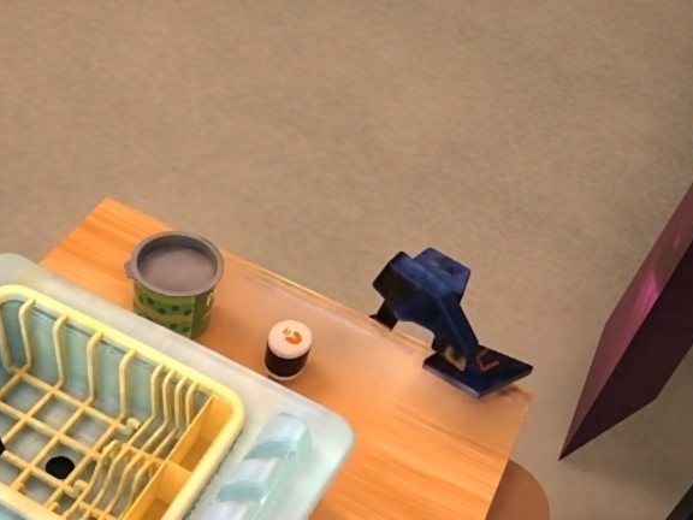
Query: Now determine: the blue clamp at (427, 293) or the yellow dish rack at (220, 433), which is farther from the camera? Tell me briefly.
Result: the blue clamp
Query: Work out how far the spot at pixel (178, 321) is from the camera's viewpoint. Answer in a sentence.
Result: Its depth is about 71.9cm.
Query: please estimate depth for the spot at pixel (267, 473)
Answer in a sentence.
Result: Its depth is about 55.2cm.
